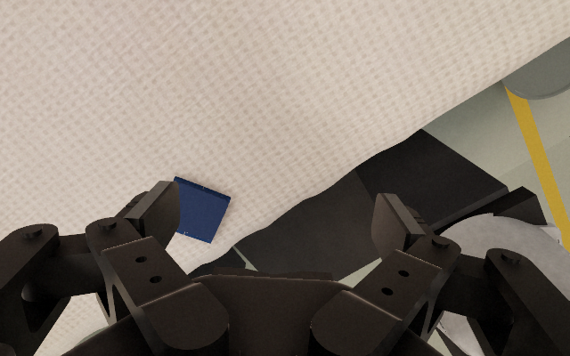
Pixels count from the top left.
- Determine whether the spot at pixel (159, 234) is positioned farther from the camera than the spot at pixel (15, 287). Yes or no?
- Yes.
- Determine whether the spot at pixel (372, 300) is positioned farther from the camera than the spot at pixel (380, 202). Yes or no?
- No.
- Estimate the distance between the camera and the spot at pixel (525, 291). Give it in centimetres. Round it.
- 8 cm.
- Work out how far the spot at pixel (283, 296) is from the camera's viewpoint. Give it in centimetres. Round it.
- 8 cm.
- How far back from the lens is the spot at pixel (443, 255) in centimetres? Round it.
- 10 cm.
